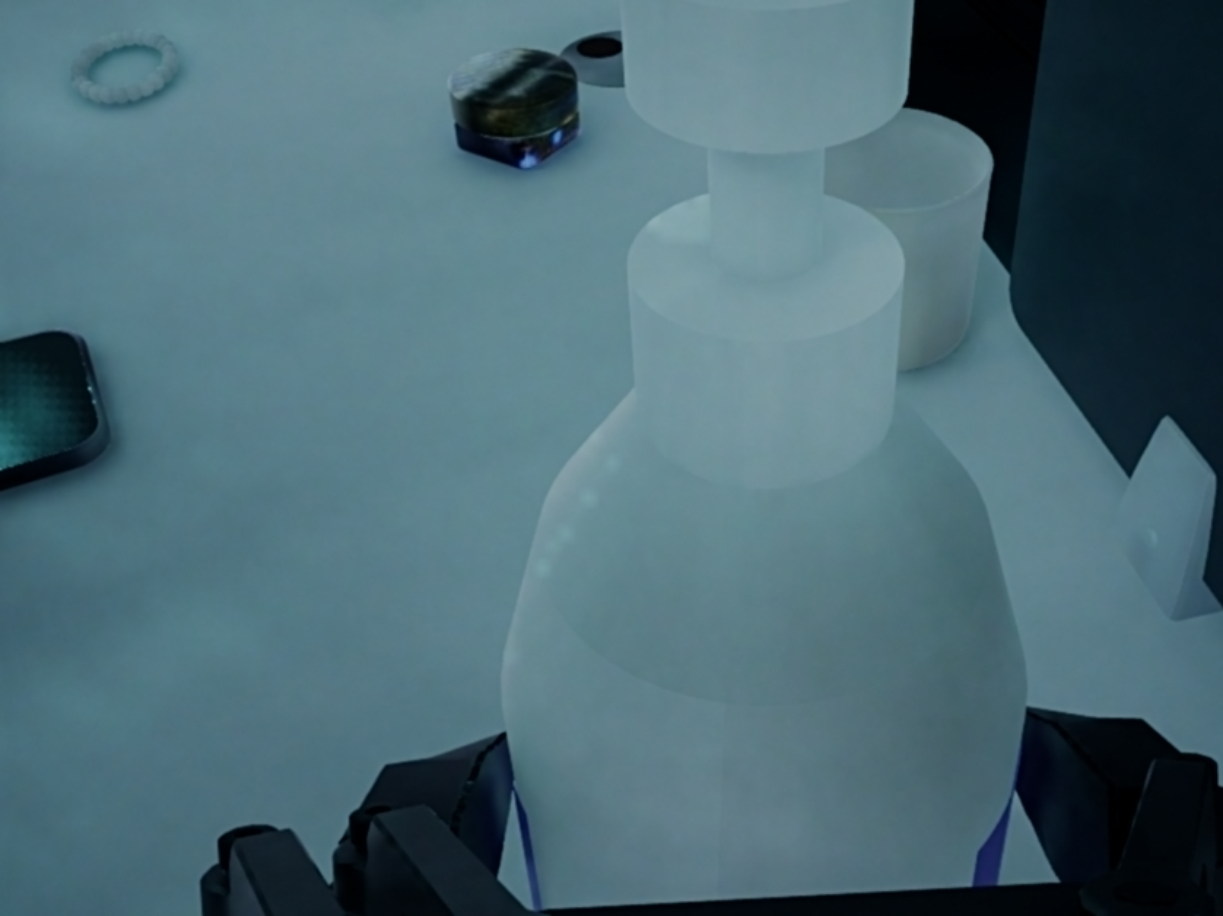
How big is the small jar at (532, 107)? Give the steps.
True span ≈ 6.1 cm
Edge pixels: (451, 112), (579, 105)
Apparent span = sqrt((579 - 451)^2 + (112 - 105)^2) = 128 px
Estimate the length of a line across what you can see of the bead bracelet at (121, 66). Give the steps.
True span ≈ 5.5 cm
Edge pixels: (70, 78), (177, 54)
Apparent span = sqrt((177 - 70)^2 + (78 - 54)^2) = 110 px
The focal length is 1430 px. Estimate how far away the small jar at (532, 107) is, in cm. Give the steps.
Depth = focal length * true span / apparent span = 1430 * 6.1 / 128 = 68.1 cm
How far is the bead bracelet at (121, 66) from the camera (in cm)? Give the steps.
Depth = focal length * true span / apparent span = 1430 * 5.5 / 110 = 71.5 cm
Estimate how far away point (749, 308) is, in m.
0.147
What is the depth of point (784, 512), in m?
0.156
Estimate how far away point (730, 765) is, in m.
0.161
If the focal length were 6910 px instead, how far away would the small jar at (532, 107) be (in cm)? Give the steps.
Depth = focal length * true span / apparent span = 6910 * 6.1 / 128 = 329.3 cm
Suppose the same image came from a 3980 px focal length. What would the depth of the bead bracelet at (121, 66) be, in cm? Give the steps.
Depth = focal length * true span / apparent span = 3980 * 5.5 / 110 = 199.0 cm
